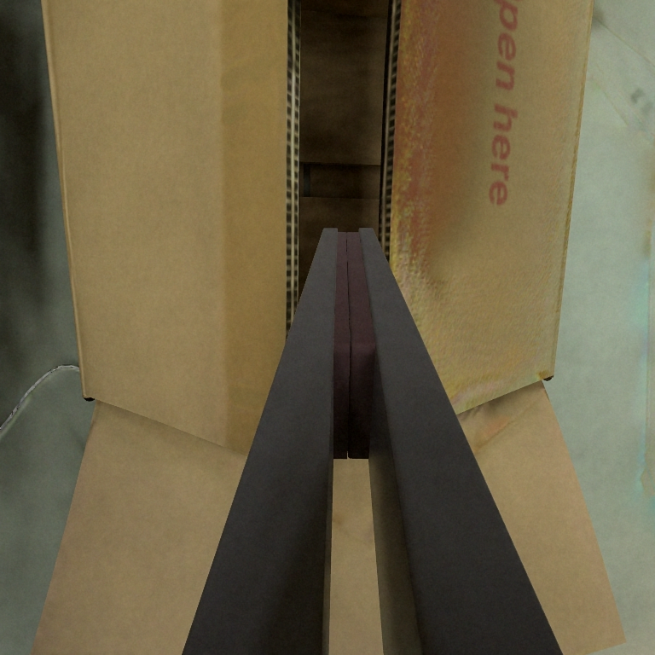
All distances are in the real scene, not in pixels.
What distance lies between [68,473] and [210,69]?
466 millimetres

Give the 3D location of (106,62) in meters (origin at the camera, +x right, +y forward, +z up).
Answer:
(-0.100, 0.176, 0.120)

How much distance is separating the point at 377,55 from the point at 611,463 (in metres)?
0.61

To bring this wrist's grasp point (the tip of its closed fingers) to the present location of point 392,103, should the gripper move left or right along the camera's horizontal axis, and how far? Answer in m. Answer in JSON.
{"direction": "right", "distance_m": 0.021}

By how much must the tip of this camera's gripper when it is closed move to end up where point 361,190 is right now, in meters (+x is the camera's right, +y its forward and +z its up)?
(0.032, 0.332, 0.136)

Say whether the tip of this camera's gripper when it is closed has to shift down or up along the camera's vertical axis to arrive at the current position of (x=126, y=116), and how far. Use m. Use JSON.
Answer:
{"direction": "up", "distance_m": 0.079}

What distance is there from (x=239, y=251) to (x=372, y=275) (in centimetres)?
9.4

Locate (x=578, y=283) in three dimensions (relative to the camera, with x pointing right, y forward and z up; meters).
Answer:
(0.322, 0.499, 0.056)

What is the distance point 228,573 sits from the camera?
0.076ft

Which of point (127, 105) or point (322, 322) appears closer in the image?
point (322, 322)

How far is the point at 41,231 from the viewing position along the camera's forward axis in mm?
394

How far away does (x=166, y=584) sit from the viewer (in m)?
0.18

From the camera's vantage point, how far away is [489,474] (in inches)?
9.09

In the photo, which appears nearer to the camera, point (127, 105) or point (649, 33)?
point (127, 105)

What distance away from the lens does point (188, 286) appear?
0.546ft

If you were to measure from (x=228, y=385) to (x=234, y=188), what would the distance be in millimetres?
77

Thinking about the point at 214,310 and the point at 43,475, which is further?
the point at 43,475

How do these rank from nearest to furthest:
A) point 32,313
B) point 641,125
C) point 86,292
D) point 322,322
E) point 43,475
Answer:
point 322,322 < point 86,292 < point 32,313 < point 43,475 < point 641,125

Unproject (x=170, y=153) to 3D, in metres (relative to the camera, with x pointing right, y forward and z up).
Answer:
(-0.066, 0.163, 0.072)

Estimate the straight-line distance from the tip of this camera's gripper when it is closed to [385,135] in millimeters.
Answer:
89

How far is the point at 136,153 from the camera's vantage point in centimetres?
17.4

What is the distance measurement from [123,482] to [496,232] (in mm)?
238

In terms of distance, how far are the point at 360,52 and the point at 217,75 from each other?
1.065ft

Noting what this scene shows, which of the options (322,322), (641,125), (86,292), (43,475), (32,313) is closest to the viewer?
(322,322)

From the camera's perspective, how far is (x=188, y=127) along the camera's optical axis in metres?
0.15

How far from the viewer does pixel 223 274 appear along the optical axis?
0.506 ft

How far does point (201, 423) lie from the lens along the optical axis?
0.564ft
